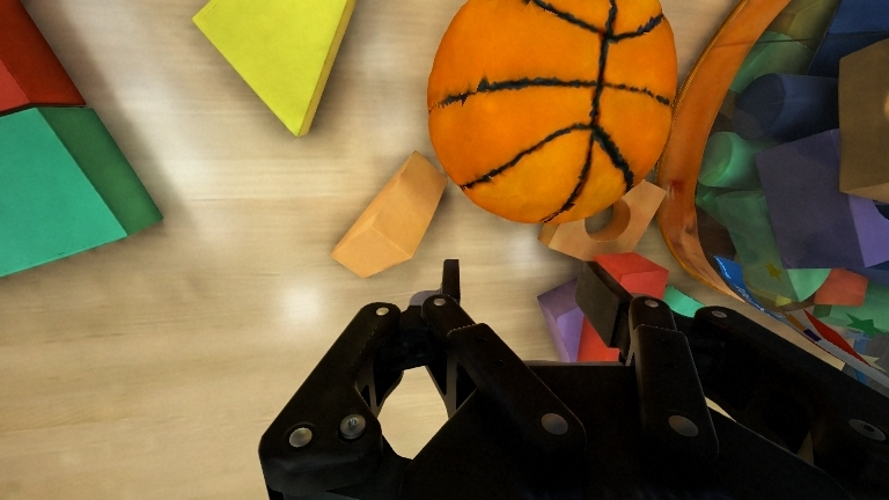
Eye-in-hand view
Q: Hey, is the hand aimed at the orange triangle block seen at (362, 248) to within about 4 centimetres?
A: no
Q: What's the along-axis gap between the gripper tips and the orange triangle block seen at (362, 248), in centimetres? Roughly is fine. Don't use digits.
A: seven centimetres
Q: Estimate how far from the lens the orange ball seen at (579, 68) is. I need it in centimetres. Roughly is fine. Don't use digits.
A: fifteen centimetres
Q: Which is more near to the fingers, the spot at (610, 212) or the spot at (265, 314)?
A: the spot at (610, 212)
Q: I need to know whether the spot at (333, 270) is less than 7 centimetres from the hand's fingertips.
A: no
